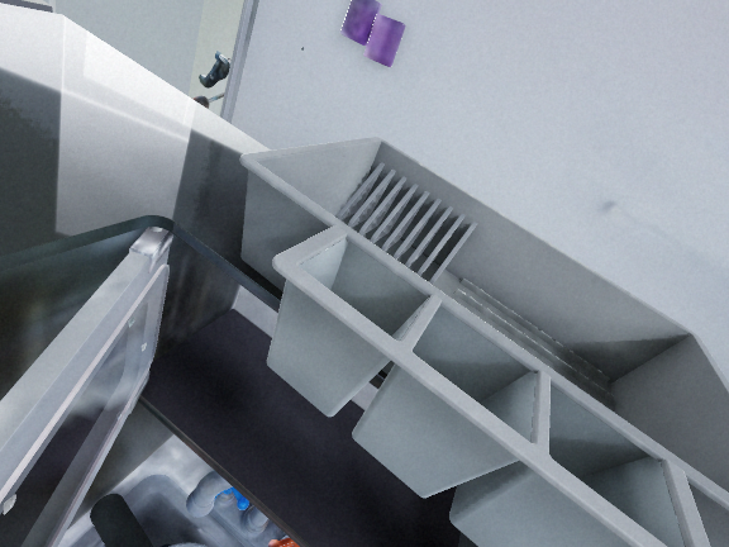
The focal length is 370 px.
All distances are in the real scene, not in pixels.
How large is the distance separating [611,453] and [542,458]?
0.180ft

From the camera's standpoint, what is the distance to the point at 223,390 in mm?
300

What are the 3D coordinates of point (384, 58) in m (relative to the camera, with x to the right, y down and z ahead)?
(0.023, -0.289, 0.499)

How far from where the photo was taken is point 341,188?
0.244 meters

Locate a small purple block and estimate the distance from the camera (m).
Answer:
(387, 36), 0.486 m

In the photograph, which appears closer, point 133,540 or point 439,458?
point 439,458

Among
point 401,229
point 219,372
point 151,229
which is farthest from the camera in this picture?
point 219,372

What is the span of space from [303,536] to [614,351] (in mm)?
239

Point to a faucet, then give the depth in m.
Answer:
(201, 504), 0.305 m

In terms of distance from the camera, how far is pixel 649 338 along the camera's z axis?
9.48 inches

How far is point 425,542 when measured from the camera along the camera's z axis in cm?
28.7

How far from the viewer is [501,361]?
0.442 ft

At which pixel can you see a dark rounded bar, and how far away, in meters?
[123, 527], 0.344 meters

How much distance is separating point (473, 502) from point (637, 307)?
0.185m

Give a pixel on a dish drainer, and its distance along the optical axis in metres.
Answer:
(643, 398), 0.223 metres

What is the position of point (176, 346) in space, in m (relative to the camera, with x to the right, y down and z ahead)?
(-0.166, 0.063, 0.310)

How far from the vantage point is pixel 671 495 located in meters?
0.110

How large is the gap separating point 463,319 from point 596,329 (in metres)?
0.166

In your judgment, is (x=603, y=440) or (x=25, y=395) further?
(x=603, y=440)

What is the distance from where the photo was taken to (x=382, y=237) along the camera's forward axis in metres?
0.270

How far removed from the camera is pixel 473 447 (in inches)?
4.16
